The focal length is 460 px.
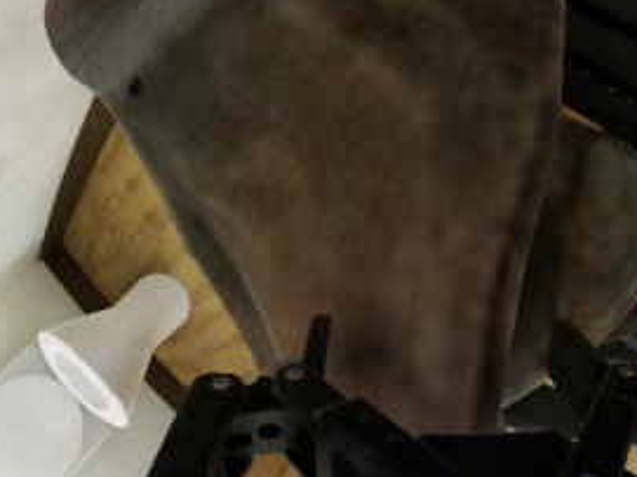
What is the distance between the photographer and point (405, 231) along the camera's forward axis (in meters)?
0.14

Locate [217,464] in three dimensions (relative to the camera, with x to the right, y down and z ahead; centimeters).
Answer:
(-2.3, 4.8, 8.9)

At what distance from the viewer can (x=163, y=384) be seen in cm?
178.7

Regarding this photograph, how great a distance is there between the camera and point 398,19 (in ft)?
0.55

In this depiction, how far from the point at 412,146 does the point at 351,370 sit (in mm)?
81

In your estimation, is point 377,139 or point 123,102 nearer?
point 377,139

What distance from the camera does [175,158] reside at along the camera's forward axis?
0.25m

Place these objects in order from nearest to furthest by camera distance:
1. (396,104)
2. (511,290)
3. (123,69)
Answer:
(511,290), (396,104), (123,69)

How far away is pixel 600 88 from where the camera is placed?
165 mm

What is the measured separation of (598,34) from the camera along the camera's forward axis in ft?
0.51

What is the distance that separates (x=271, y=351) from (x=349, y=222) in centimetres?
10.5

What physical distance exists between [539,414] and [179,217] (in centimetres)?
24.5

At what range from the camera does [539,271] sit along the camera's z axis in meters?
0.17

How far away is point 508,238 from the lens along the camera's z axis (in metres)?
0.12

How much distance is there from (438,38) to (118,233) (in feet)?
4.68

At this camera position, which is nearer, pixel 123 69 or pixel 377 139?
pixel 377 139

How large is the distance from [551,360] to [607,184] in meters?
0.07

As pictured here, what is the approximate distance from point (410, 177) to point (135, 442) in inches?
72.76

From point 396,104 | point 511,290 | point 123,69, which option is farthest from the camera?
point 123,69

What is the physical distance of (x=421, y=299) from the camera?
0.13 metres

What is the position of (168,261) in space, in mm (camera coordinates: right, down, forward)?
(-450, 65, 1326)

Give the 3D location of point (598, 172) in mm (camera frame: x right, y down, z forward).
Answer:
(107, -27, 153)
